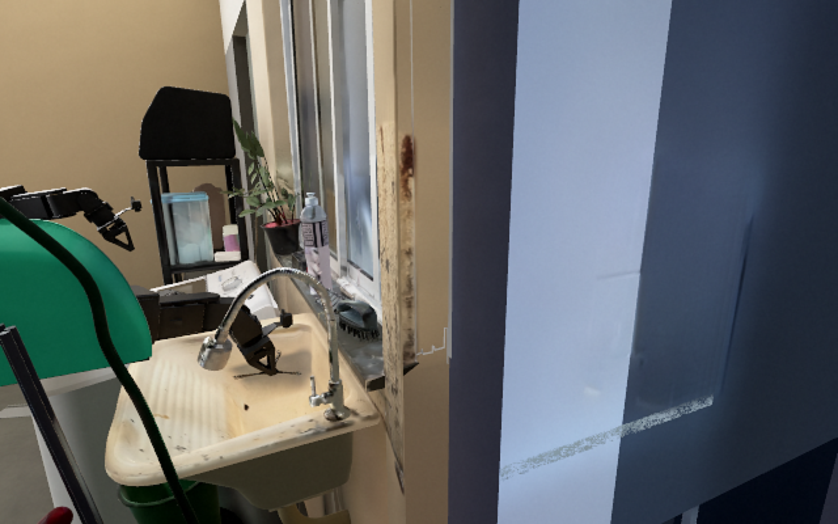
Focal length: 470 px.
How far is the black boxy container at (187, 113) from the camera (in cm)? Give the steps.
Physical size: about 24.7 cm
Edge pixels: (187, 89), (187, 159)
Size in the image = 159 - 89 = 70 px
Distance from the camera = focal length * physical size / size in the image = 470 * 24.7 / 70 = 165.8 cm
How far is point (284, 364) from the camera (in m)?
1.259
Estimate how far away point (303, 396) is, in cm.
127.2
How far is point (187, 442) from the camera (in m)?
0.888
